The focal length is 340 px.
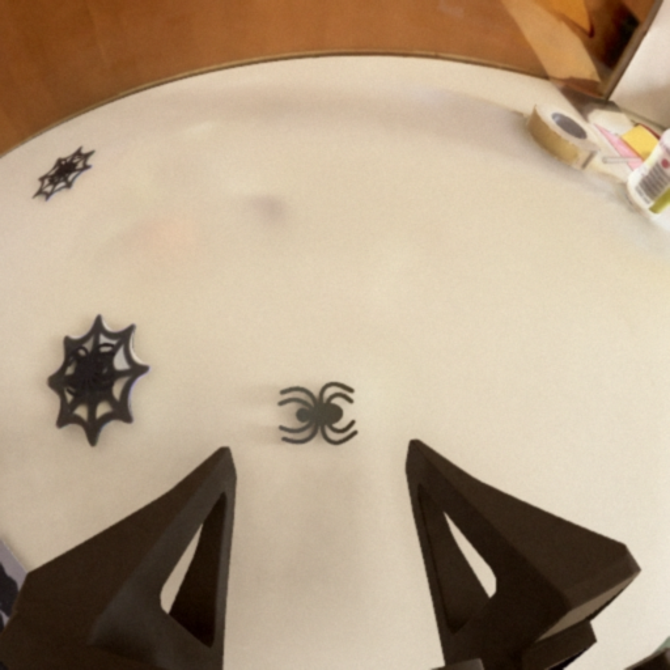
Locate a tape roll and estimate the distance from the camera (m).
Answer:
(563,145), 0.202 m

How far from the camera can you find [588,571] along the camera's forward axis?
3.3 cm

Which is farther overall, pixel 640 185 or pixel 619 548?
pixel 640 185

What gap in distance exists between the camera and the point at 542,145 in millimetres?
218

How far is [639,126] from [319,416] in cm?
58.1

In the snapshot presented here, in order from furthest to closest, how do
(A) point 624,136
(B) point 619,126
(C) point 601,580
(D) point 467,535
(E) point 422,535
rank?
(B) point 619,126
(A) point 624,136
(E) point 422,535
(D) point 467,535
(C) point 601,580

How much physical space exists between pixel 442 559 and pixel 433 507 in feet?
0.056

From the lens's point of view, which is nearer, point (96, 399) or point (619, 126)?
point (96, 399)

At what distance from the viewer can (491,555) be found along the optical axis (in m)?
0.050

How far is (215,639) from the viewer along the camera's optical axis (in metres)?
0.061

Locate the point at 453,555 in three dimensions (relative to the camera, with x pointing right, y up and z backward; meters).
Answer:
(0.034, -0.064, -0.079)

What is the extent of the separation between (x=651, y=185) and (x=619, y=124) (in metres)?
0.212

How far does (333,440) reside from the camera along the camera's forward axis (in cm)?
13.1

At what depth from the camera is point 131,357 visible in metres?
0.138

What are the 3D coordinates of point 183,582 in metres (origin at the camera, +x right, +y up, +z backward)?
(-0.043, -0.070, -0.071)

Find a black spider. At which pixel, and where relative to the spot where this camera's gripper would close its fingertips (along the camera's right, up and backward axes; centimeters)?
[323,412], offset (0.0, 0.9, -3.0)

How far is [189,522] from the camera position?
6.2 cm

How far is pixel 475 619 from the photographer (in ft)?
0.169

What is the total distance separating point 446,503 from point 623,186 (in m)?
0.337
